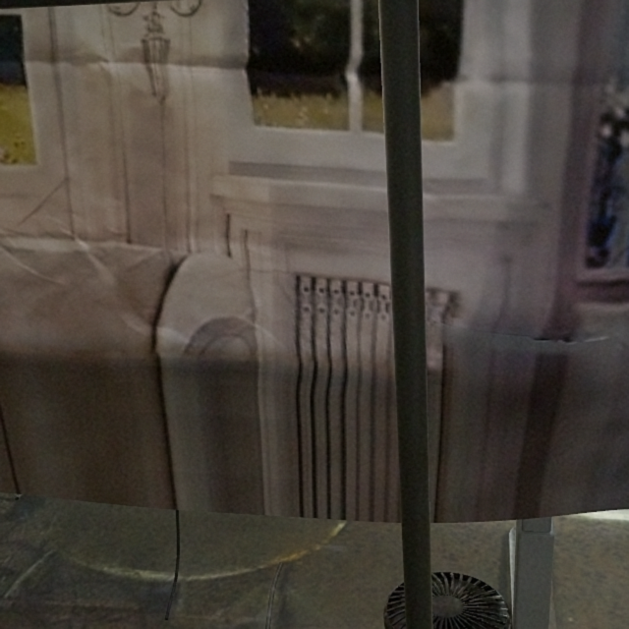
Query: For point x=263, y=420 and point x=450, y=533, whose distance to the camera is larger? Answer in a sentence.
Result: Of point x=263, y=420 and point x=450, y=533, the one farther from the camera is point x=450, y=533.
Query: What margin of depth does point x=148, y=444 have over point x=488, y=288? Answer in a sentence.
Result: From the viewpoint, point x=148, y=444 is farther than point x=488, y=288 by approximately 152 mm.
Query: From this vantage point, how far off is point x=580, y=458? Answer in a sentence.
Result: The distance from the camera to point x=580, y=458 is 795 mm.
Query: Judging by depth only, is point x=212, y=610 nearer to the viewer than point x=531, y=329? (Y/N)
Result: N
